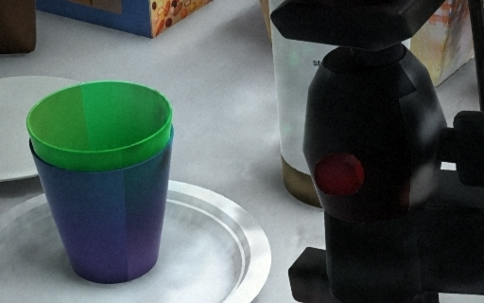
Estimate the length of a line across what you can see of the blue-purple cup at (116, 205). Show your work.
Real size ≈ 6.3 cm
Endpoints: (51, 212), (166, 201)
Size in the image = √((166 - 51)² + (212 - 201)²) = 116 px
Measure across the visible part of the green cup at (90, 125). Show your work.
Real size ≈ 7.9 cm
Endpoints: (26, 125), (171, 125)
Size in the image = 171 - 26 = 145 px
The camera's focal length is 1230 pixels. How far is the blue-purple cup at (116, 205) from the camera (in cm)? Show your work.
Depth = focal length · real size / size in the image = 1230 · 6.3 / 116 = 66.8 cm
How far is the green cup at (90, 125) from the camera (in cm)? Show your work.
Depth = focal length · real size / size in the image = 1230 · 7.9 / 145 = 67.0 cm
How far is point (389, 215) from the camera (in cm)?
30.5
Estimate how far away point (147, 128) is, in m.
0.70
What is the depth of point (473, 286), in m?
0.32
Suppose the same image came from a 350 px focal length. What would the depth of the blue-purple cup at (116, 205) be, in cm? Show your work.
Depth = focal length · real size / size in the image = 350 · 6.3 / 116 = 19.0 cm
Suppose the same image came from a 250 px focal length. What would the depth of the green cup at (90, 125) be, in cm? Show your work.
Depth = focal length · real size / size in the image = 250 · 7.9 / 145 = 13.6 cm
